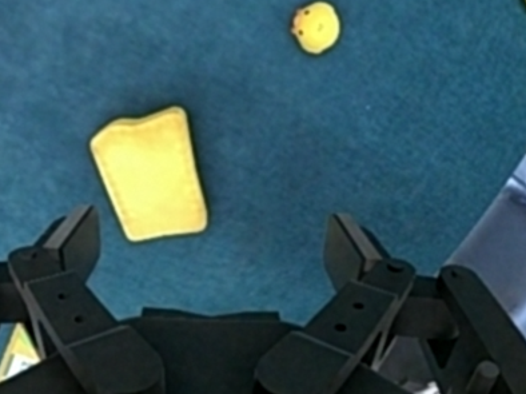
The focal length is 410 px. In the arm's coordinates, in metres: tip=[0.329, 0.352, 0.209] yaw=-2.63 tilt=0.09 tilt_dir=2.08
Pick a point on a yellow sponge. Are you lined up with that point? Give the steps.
Yellow sponge: at (140, 182)
Spot straight below the gripper: (216, 112)
Error right in the image ≈ -0.056 m
Error up in the image ≈ -0.051 m
Image right, in the arm's axes = (cos(yaw), sin(yaw)) = (cos(-2.63), sin(-2.63)) = (-0.872, -0.490)
Image up, in the arm's axes = (-sin(yaw), cos(yaw)) = (0.490, -0.872)
Move = error right * image right + error up * image up = -0.056 * (-0.872, -0.490) + (-0.051) * (0.490, -0.872) = (0.024, 0.072) m
Target = tip + move = (0.329, 0.352) + (0.024, 0.072) = (0.353, 0.424) m
Distance to move = sqrt(0.024^2 + 0.072^2) = 0.076 m
Lined up (within 0.02 m)? 0.076 >= 0.02, so no
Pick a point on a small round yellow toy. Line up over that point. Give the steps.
Small round yellow toy: at (314, 31)
Spot straight below the gripper: (216, 112)
Error right in the image ≈ 0.066 m
Error up in the image ≈ 0.067 m
Image right, in the arm's axes = (cos(yaw), sin(yaw)) = (cos(-2.63), sin(-2.63)) = (-0.872, -0.490)
Image up, in the arm's axes = (-sin(yaw), cos(yaw)) = (0.490, -0.872)
Move = error right * image right + error up * image up = 0.066 * (-0.872, -0.490) + 0.067 * (0.490, -0.872) = (-0.025, -0.091) m
Target = tip + move = (0.329, 0.352) + (-0.025, -0.091) = (0.304, 0.261) m
Distance to move = sqrt((-0.025)^2 + (-0.091)^2) = 0.094 m
Already lined up (within 0.02 m)? 0.094 >= 0.02, so no
